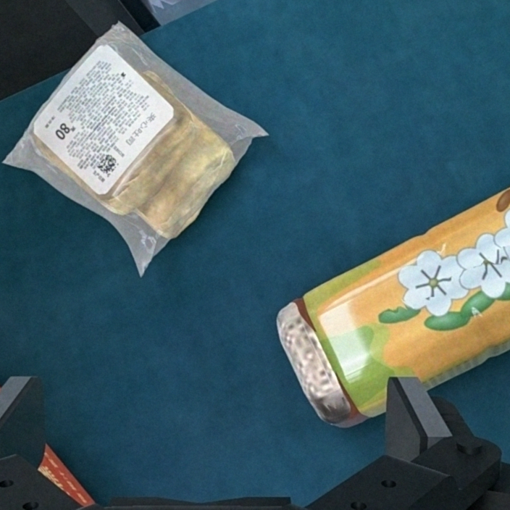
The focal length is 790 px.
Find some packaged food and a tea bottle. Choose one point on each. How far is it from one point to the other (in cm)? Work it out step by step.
Packaged food: pixel (120, 160), depth: about 42.2 cm
Tea bottle: pixel (496, 261), depth: about 33.8 cm
Gap across the image: about 18.3 cm
Depth gap = 42.2 - 33.8 = 8.4 cm
Total distance = sqrt(gap across the image^2 + depth gap^2) = sqrt(18.3^2 + 8.4^2) = 20.1 cm
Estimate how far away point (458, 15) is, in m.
0.441
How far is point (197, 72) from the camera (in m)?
0.482
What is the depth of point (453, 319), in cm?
33.7
